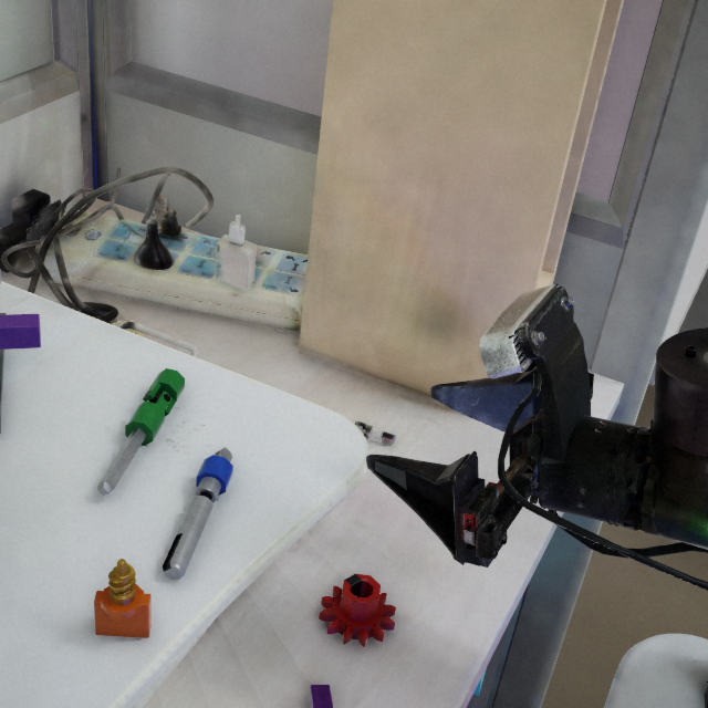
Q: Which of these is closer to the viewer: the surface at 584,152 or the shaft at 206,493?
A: The shaft at 206,493
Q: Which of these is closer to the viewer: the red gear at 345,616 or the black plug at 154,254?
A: The red gear
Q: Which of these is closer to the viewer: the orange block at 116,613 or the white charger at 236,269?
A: The orange block
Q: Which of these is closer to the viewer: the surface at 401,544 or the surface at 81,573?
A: The surface at 81,573
